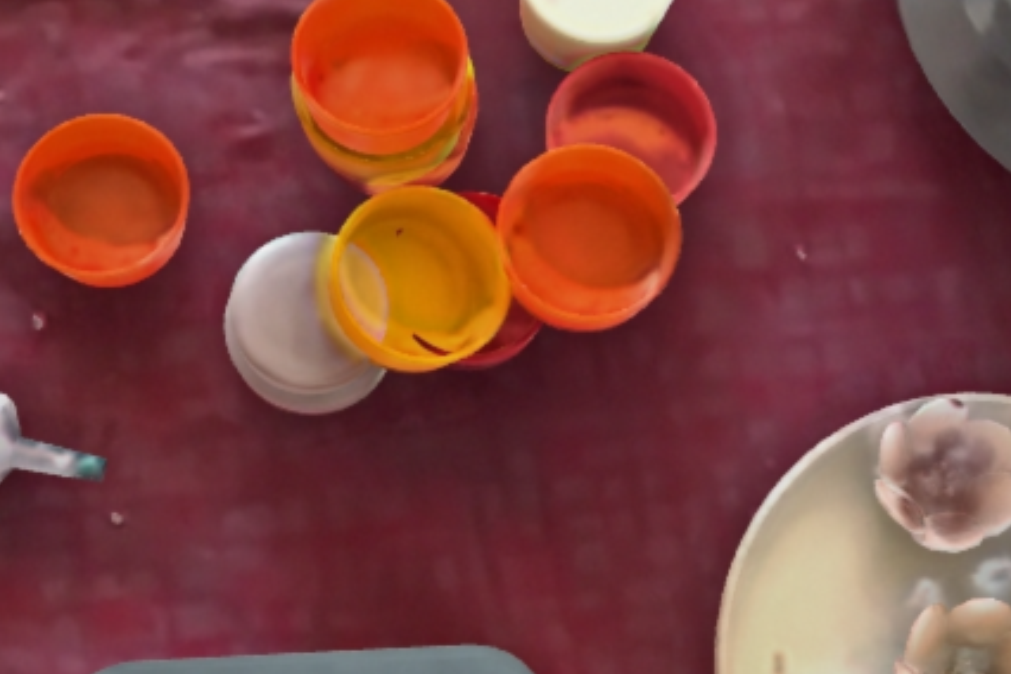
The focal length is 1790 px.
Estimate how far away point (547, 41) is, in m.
0.325
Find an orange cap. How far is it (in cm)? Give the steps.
Location: (577, 252)
Edges: (588, 145), (588, 331)
Apparent span = 331 − 145 = 186 px
Physical span ≈ 3.1 cm
Distance = focal length × physical span / apparent span = 1790 × 3.1 / 186 = 29.8 cm
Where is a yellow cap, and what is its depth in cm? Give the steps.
Location: (461, 281)
Edges: (391, 189), (441, 367)
Apparent span = √((441 − 391)² + (367 − 189)²) = 185 px
Physical span ≈ 3.1 cm
Distance = focal length × physical span / apparent span = 1790 × 3.1 / 185 = 30.0 cm
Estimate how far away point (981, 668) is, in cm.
30.0
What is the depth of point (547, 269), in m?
0.307
